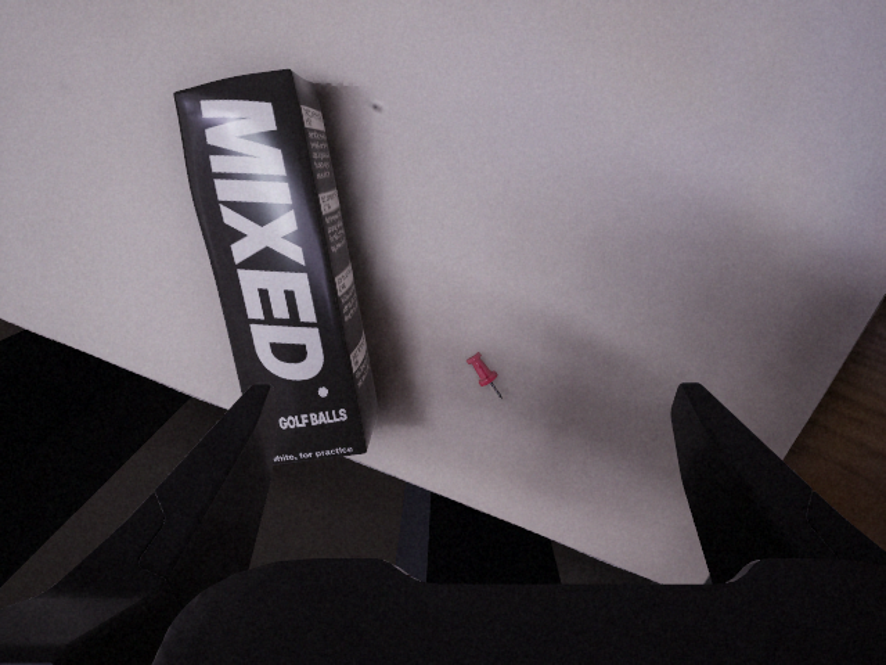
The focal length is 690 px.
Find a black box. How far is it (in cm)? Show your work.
Pixel: (272, 333)
Opposite edges: (240, 75), (317, 459)
Apparent size = √((317 - 240)² + (459 - 75)²) = 392 px
Real size ≈ 13.4 cm
Distance from the camera = focal length · real size / apparent size = 690 · 13.4 / 392 = 23.6 cm
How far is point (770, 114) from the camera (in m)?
0.261
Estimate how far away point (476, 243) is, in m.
0.273
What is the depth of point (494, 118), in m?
0.260
